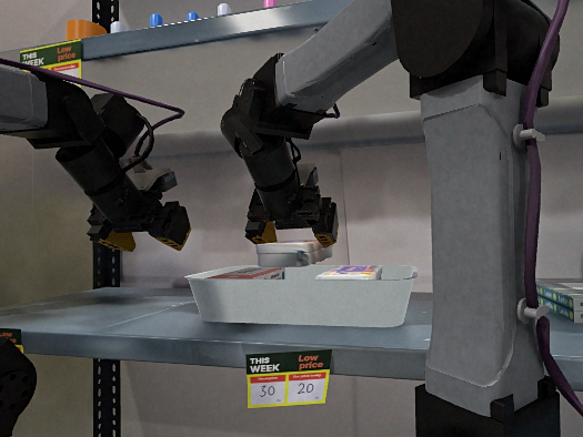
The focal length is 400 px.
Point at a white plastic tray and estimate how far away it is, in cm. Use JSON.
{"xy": [358, 308], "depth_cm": 50.7}
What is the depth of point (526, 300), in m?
0.23
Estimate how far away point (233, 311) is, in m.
0.55
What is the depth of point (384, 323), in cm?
50.5
